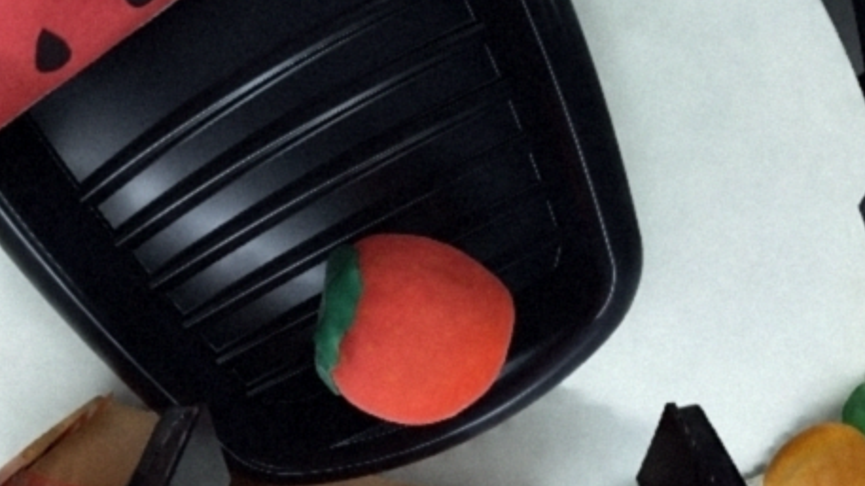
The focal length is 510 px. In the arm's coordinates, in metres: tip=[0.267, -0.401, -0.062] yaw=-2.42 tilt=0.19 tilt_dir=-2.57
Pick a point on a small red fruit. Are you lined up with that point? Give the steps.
Small red fruit: at (383, 350)
Where the gripper would land: (416, 341)
Error right in the image ≈ -0.008 m
Error up in the image ≈ -0.001 m
Image right, in the arm's axes = (cos(yaw), sin(yaw)) = (cos(-2.42), sin(-2.42)) = (-0.751, -0.661)
Image up, in the arm's axes = (-sin(yaw), cos(yaw)) = (0.661, -0.751)
Move = error right × image right + error up × image up = -0.008 × (-0.751, -0.661) + (-0.001) × (0.661, -0.751) = (0.005, 0.006) m
Goal = tip + move = (0.267, -0.401) + (0.005, 0.006) = (0.272, -0.395) m
Distance to move = √(0.005² + 0.006²) = 0.008 m
Lined up (within 0.02 m)? 0.008 < 0.02, so yes
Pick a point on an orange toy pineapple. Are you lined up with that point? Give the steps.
Orange toy pineapple: at (845, 464)
Where the gripper would land: (416, 341)
Error right in the image ≈ 0.293 m
Error up in the image ≈ -0.147 m
Image right, in the arm's axes = (cos(yaw), sin(yaw)) = (cos(-2.42), sin(-2.42)) = (-0.751, -0.661)
Image up, in the arm's axes = (-sin(yaw), cos(yaw)) = (0.661, -0.751)
Move = error right × image right + error up × image up = 0.293 × (-0.751, -0.661) + (-0.147) × (0.661, -0.751) = (-0.317, -0.083) m
Goal = tip + move = (0.267, -0.401) + (-0.317, -0.083) = (-0.050, -0.484) m
Distance to move = √((-0.317)² + (-0.083)²) = 0.328 m
Lined up (within 0.02 m)? 0.328 ≥ 0.02, so no
